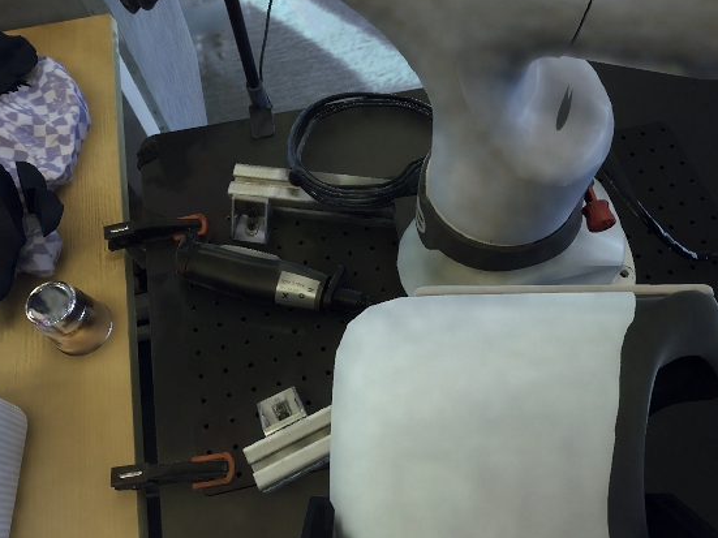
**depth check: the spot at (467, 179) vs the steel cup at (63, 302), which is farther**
the steel cup at (63, 302)

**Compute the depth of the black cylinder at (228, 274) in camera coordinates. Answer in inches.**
22.3 inches

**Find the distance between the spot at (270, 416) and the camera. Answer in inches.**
20.9 inches

